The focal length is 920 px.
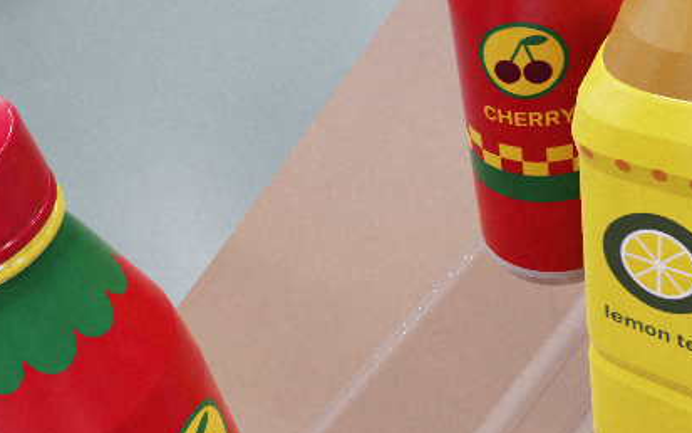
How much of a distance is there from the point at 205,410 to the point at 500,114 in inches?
6.13

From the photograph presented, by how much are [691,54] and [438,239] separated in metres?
0.367

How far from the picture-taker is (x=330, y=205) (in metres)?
0.636

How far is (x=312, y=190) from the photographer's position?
2.142 ft

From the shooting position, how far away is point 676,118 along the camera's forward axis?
0.771 feet

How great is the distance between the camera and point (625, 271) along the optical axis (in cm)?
28.0

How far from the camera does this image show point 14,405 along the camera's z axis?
17.0 centimetres

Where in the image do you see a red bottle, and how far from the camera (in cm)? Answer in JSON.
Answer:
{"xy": [20, 378], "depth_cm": 16.8}

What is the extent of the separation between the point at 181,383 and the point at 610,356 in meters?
0.172

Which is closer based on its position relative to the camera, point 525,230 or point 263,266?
point 525,230

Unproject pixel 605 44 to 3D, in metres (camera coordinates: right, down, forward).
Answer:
(0.069, -0.046, 0.254)

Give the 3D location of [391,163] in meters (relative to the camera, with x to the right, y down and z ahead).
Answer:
(0.032, -0.037, 0.657)

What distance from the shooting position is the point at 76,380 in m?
0.172

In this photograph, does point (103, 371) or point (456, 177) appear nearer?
point (103, 371)

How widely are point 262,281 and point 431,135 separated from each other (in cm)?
17.2

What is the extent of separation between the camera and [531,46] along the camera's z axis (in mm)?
287

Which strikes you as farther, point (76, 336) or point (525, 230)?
point (525, 230)

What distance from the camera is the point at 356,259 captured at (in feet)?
1.940
